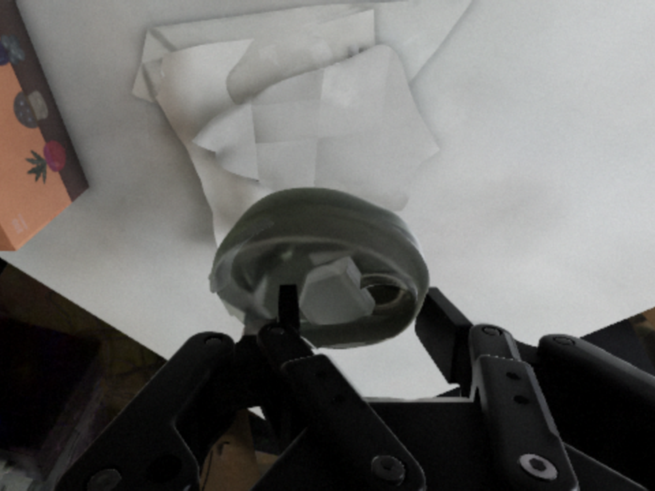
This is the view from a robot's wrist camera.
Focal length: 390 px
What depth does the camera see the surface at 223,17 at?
31.3 cm
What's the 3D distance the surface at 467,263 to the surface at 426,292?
31.6 cm
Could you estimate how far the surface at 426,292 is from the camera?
15.8 cm
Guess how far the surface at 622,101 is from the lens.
34.7 cm
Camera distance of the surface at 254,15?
30.7 cm
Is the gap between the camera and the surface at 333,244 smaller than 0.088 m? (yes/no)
No
